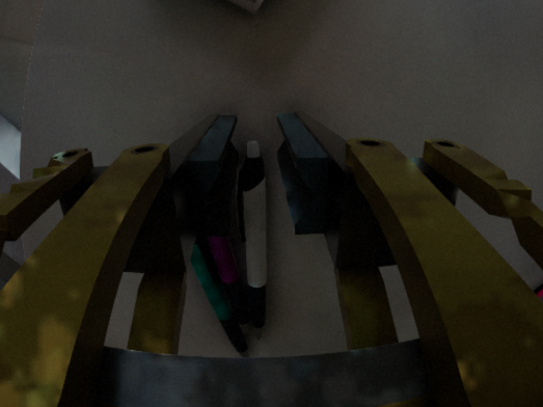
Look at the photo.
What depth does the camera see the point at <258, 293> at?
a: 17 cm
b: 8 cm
a

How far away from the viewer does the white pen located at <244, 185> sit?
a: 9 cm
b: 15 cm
b

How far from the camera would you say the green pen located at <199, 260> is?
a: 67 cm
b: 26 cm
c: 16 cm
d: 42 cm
c

